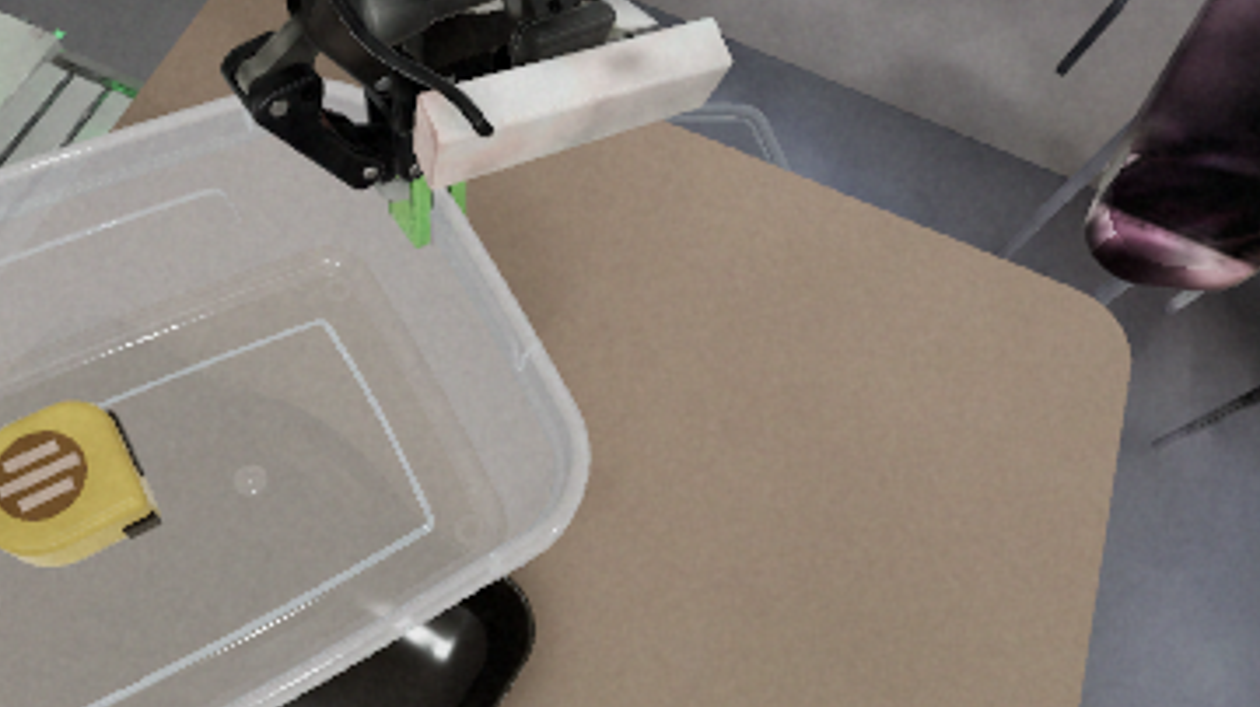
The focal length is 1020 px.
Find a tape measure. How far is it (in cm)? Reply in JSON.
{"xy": [61, 516], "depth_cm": 38.4}
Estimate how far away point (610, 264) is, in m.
0.59
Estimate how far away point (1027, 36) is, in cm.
195.2
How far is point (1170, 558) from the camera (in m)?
1.54
